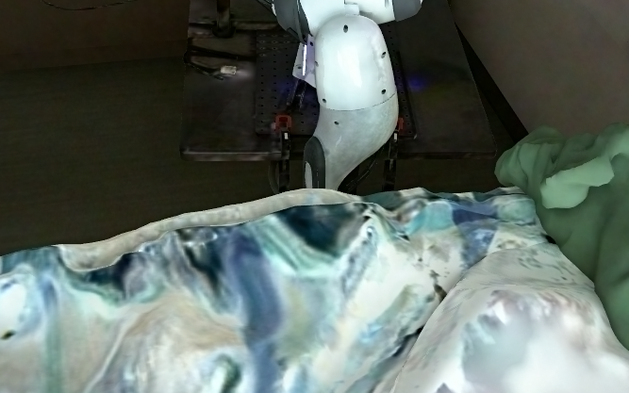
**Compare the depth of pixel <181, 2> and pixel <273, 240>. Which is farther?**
Pixel <181, 2>

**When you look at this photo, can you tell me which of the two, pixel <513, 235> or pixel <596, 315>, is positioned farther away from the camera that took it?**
Pixel <513, 235>

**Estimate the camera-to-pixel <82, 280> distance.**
83.0 cm

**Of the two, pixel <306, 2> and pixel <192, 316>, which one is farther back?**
Pixel <306, 2>

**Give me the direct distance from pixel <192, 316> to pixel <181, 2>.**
213.1 cm

